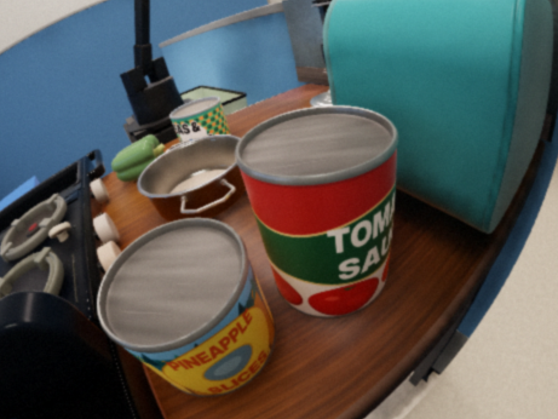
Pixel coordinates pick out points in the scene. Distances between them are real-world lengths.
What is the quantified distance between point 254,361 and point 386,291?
0.08 m

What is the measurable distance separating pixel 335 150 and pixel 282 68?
0.51 metres

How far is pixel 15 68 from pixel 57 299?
1.92m

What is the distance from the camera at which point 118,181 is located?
32.5 centimetres

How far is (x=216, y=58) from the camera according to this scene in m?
0.72

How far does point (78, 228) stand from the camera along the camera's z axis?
0.21 m

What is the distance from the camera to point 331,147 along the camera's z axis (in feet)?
0.35

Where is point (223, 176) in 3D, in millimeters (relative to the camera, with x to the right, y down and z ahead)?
(-40, -24, 205)

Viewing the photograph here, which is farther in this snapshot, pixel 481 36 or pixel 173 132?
pixel 173 132

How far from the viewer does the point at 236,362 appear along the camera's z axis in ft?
0.34

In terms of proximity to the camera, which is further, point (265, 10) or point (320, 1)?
point (265, 10)

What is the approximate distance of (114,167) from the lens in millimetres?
291

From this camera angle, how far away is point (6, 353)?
0.07m

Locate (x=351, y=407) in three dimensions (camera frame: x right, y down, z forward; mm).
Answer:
(32, 83, 99)

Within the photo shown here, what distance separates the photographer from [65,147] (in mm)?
1440

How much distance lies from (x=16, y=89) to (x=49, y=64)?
255 millimetres

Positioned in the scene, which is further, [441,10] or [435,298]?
[435,298]
